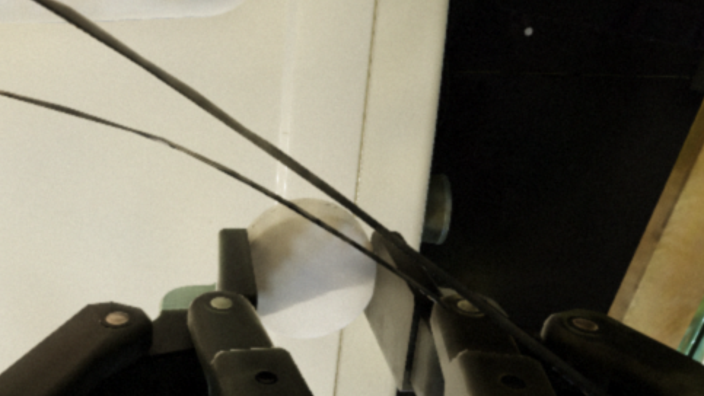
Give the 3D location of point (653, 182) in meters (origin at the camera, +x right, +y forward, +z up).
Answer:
(0.617, 1.653, 0.025)

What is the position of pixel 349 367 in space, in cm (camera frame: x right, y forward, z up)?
(-0.4, 47.0, -11.4)

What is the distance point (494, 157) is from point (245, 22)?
121.3cm

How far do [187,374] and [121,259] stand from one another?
0.32 m

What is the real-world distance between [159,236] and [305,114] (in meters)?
0.12

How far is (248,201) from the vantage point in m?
0.43

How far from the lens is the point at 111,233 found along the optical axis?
413mm

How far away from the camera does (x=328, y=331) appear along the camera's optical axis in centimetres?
17.0

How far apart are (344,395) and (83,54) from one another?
0.910ft

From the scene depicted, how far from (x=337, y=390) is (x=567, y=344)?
0.36 metres

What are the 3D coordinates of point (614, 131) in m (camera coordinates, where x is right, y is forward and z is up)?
(0.520, 1.601, 0.130)

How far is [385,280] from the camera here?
0.16 metres

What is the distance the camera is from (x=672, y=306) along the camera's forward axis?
0.79m

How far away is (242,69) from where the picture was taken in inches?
15.96

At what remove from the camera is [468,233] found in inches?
62.93

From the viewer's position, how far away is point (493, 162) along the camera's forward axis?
156.4 cm

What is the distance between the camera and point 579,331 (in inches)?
5.07
